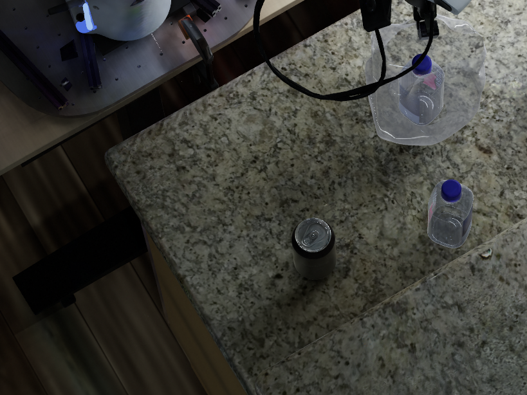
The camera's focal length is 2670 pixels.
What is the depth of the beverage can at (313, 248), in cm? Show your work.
Real size ≈ 6.5 cm
Edges: (292, 250), (335, 247)
Apparent size = sqrt((335 - 292)^2 + (250 - 247)^2) = 43 px
Depth = focal length * real size / apparent size = 2670 * 6.5 / 43 = 403.6 cm
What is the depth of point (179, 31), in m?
4.328
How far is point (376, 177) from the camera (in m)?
4.173
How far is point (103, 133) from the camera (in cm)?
520.6
